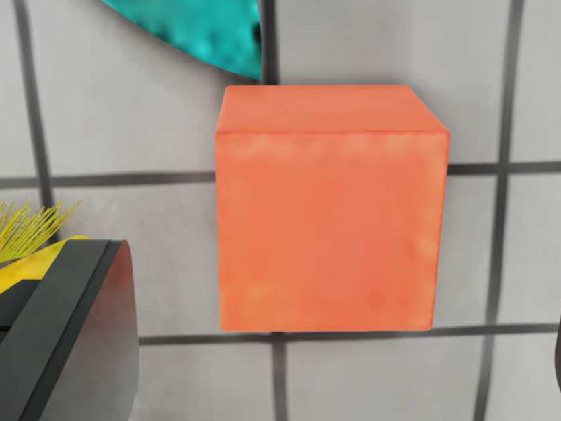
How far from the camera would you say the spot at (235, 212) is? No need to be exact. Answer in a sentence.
The estimated depth of the spot at (235, 212) from the camera is 0.11 meters.

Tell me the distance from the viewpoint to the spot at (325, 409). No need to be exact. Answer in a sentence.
The camera sees the spot at (325, 409) at a depth of 0.17 meters.

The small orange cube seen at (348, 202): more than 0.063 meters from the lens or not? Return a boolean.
true

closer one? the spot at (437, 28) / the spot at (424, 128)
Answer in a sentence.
Out of the spot at (437, 28) and the spot at (424, 128), closest to the camera is the spot at (424, 128).

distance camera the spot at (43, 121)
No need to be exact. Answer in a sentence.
The depth of the spot at (43, 121) is 0.14 meters.

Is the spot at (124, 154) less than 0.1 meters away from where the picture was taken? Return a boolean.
false

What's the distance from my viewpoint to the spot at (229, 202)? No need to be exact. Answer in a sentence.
Judging by eye, the spot at (229, 202) is 0.11 meters from the camera.

